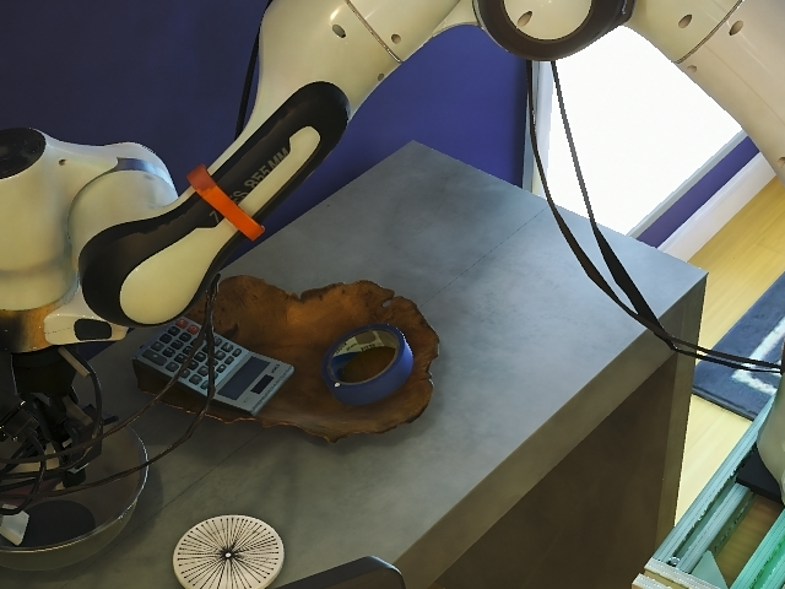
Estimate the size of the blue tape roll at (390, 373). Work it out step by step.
Actual size ≈ 9.3 cm
Edges: (326, 384), (406, 344)
Size in pixels = √((406 - 326)² + (384 - 344)²) = 89 px
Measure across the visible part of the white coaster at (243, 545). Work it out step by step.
Actual size ≈ 10.3 cm
Edges: (174, 552), (283, 552)
Size in pixels = 283 - 174 = 109 px
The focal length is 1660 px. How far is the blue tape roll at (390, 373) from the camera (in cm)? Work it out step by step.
Distance = focal length · actual size / size in pixels = 1660 · 9.3 / 89 = 173.5 cm
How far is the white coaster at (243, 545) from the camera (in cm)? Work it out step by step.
Distance = focal length · actual size / size in pixels = 1660 · 10.3 / 109 = 156.9 cm
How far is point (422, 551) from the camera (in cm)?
161.7
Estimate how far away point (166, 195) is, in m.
1.35
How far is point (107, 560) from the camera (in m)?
1.57
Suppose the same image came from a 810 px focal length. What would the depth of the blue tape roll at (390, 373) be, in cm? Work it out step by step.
Distance = focal length · actual size / size in pixels = 810 · 9.3 / 89 = 84.6 cm
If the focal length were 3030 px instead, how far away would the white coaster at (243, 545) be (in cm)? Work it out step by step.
Distance = focal length · actual size / size in pixels = 3030 · 10.3 / 109 = 286.3 cm
